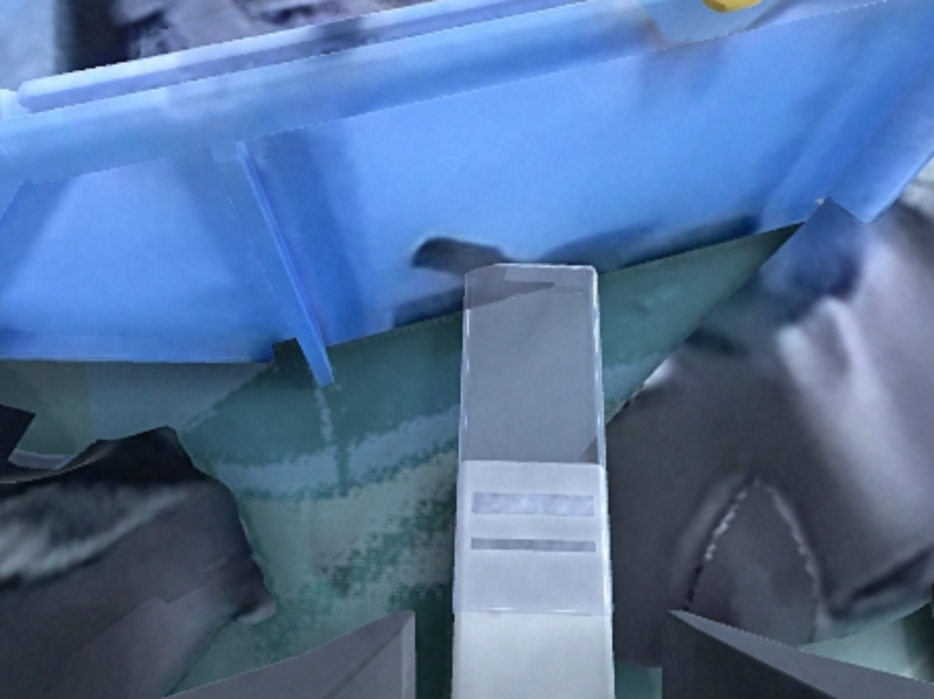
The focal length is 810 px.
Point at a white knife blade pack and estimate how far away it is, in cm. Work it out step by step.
Position in the image: (542, 440)
Endpoints: (456, 509), (608, 509)
Size in the image = 608 − 456 = 152 px
Physical size ≈ 2.2 cm
Distance = focal length × physical size ÷ size in the image = 810 × 2.2 ÷ 152 = 11.7 cm
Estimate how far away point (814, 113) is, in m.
0.123
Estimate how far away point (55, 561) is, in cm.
11.4
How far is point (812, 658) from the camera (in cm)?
7.4
